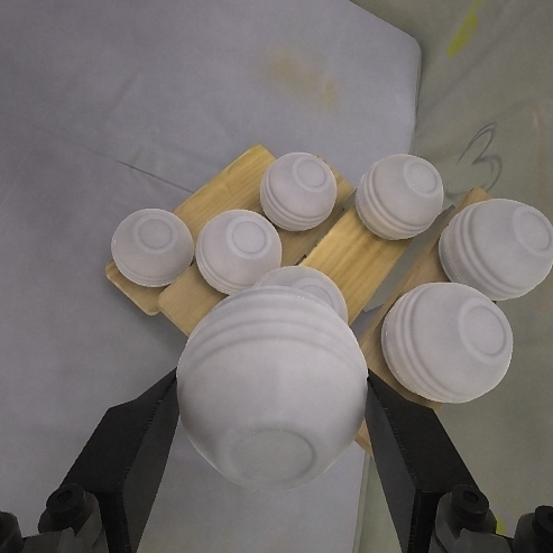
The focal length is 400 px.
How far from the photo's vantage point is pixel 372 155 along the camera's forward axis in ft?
1.71

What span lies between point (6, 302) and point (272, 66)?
41.2 cm

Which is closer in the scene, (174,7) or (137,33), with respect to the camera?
(137,33)

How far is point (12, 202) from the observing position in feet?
1.16

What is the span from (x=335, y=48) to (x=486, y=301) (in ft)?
1.68

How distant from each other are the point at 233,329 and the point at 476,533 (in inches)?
2.70

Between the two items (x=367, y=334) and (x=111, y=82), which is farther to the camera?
(x=111, y=82)

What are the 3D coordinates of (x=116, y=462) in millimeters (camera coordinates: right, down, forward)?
(-35, 40, 86)

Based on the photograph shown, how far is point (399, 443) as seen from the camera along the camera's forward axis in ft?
0.30

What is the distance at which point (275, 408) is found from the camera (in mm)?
99

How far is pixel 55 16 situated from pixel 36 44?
0.154ft

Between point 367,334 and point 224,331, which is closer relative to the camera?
point 224,331

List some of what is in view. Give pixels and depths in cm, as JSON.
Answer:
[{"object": "white pot", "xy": [302, 407], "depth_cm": 10.0}]

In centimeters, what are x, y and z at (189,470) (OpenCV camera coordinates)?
(-7.3, 16.1, 33.0)

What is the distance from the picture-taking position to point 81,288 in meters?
0.35

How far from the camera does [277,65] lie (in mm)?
518

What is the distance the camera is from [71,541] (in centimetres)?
6.5

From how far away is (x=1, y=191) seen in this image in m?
0.35
